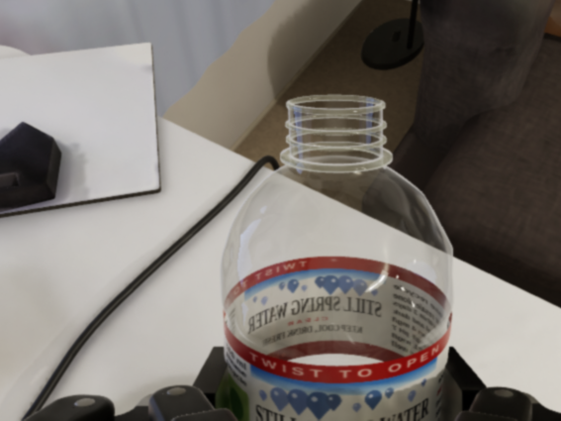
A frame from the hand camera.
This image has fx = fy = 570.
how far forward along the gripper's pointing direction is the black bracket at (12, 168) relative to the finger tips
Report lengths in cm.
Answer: About 29.0 cm.
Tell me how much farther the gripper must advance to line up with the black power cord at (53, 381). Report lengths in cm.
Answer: 20.5 cm more.
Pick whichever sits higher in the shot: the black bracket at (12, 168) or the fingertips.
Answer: In the shot, the black bracket at (12, 168) appears higher than the fingertips.
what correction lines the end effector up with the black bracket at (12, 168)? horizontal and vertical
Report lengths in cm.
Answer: Move 25.4 cm to the left and 6.9 cm up.
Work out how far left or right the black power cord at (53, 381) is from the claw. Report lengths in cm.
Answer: Roughly 18.1 cm to the left.
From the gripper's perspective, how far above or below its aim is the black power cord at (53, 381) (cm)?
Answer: Shift 7.5 cm down to line up.
